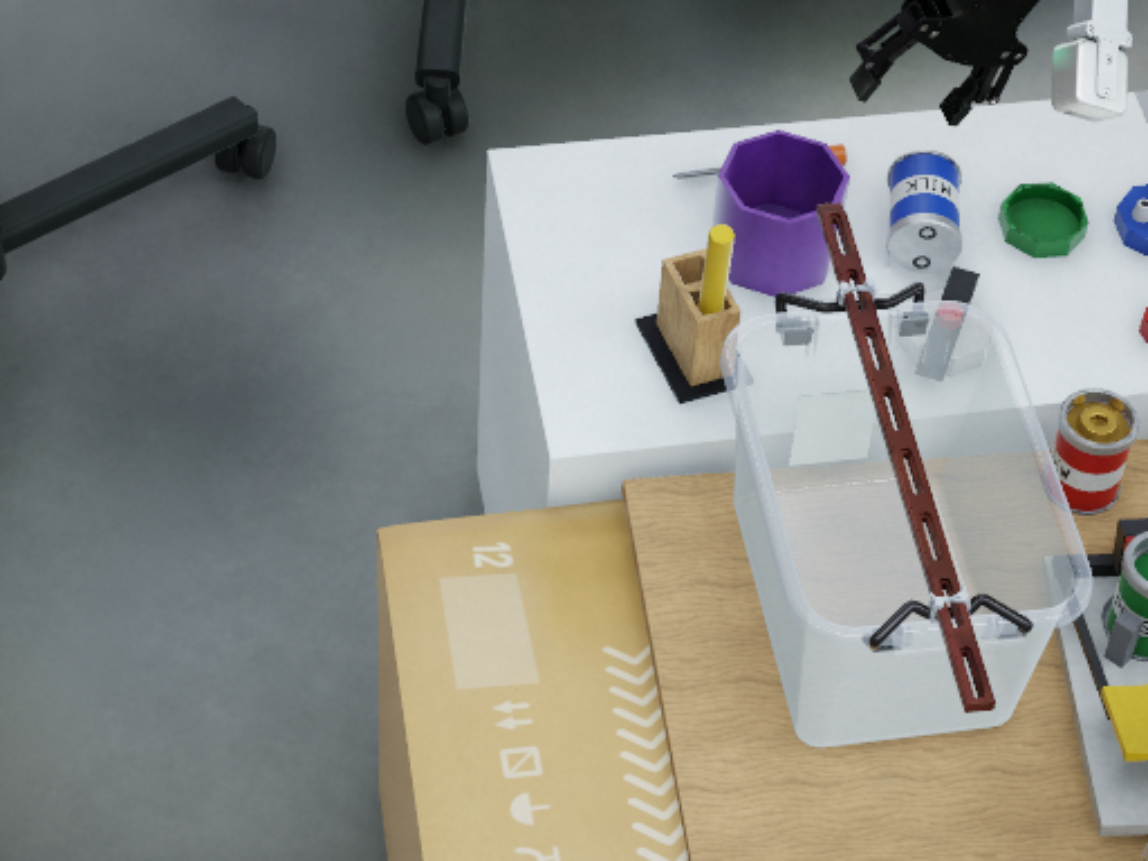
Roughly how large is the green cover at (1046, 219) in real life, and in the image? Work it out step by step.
Physical size ≈ 6.4 cm
Edge pixels: (998, 219), (1087, 219)
Size in the image = 1087 − 998 = 89 px
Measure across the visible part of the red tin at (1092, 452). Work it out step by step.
Physical size ≈ 5.0 cm
Edge pixels: (1053, 442), (1127, 461)
Size in the image = √((1127 − 1053)² + (461 − 442)²) = 76 px
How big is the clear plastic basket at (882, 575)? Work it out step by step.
Physical size ≈ 35.5 cm
Edge pixels: (822, 204), (964, 730)
Size in the image = √((964 − 822)² + (730 − 204)²) = 545 px
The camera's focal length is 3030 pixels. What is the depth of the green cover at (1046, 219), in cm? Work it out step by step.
Distance from the camera = focal length × physical size / size in the image = 3030 × 6.4 / 89 = 217.9 cm
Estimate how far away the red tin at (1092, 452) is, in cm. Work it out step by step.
Distance from the camera = focal length × physical size / size in the image = 3030 × 5.0 / 76 = 199.3 cm
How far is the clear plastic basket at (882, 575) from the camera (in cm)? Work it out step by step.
Distance from the camera = focal length × physical size / size in the image = 3030 × 35.5 / 545 = 197.4 cm
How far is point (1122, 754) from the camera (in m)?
1.916
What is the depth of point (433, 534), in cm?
204.1
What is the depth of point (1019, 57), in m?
1.940
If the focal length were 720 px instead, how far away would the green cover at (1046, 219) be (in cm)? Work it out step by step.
Distance from the camera = focal length × physical size / size in the image = 720 × 6.4 / 89 = 51.8 cm
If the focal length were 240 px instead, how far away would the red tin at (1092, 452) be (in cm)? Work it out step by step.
Distance from the camera = focal length × physical size / size in the image = 240 × 5.0 / 76 = 15.8 cm
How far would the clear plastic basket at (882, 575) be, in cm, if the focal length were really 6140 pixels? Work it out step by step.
Distance from the camera = focal length × physical size / size in the image = 6140 × 35.5 / 545 = 399.9 cm
